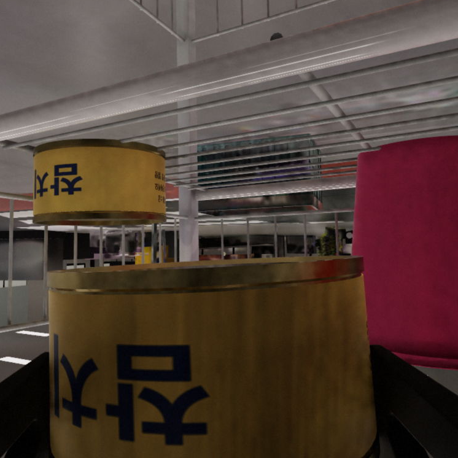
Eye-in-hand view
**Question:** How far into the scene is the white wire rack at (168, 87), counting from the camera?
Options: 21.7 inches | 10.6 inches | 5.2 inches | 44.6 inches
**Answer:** 5.2 inches

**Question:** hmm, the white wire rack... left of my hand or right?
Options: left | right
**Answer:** left

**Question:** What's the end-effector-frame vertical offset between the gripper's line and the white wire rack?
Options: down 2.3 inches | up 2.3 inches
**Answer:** up 2.3 inches

